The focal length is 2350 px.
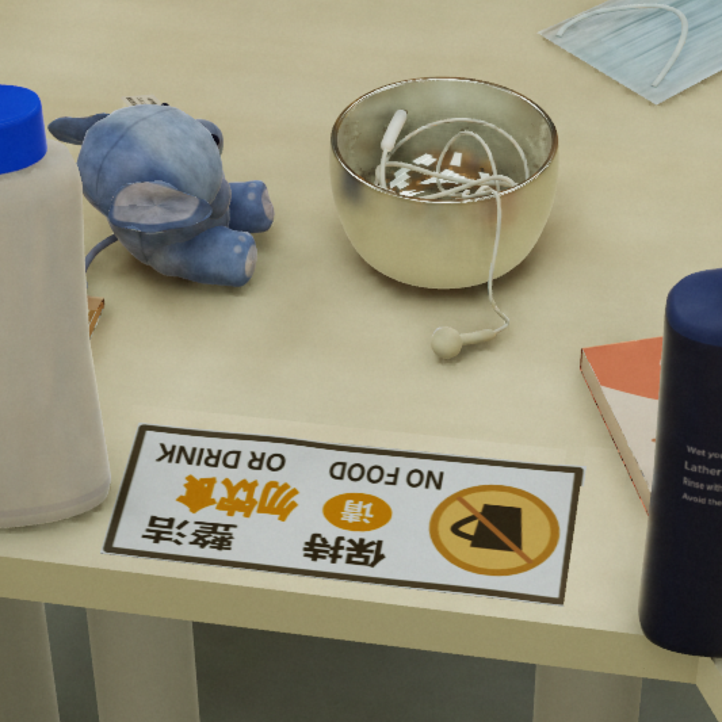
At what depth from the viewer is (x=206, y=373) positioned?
1.100 meters

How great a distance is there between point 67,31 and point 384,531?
0.453 m

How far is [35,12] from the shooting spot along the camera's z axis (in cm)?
135.6

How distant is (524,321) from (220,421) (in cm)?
16.1

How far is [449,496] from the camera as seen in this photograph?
40.63 inches

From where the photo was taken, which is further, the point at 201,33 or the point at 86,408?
the point at 201,33

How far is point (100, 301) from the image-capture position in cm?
113.2

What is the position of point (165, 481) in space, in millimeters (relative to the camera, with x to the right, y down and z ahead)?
(-86, 53, 1041)

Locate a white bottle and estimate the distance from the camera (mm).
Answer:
(0, 289), 934 mm

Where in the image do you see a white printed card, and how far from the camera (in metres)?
[436,543], 1.008 metres

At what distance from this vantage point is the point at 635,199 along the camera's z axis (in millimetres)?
1206

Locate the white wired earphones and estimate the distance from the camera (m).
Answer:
[451,343], 1.096 m

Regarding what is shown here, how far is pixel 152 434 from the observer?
1065 millimetres

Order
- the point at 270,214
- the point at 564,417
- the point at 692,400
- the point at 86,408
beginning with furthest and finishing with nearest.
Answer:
1. the point at 270,214
2. the point at 564,417
3. the point at 86,408
4. the point at 692,400

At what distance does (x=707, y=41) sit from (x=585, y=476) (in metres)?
0.376

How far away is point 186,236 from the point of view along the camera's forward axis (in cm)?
113.4

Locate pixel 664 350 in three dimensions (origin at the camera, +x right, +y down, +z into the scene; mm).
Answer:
(113, -4, 872)

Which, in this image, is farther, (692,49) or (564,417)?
(692,49)

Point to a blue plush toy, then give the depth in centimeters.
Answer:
[119, 159], 109.8 centimeters

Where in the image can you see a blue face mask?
[657, 53]

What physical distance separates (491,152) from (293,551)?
27.7 cm

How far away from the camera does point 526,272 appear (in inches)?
45.61
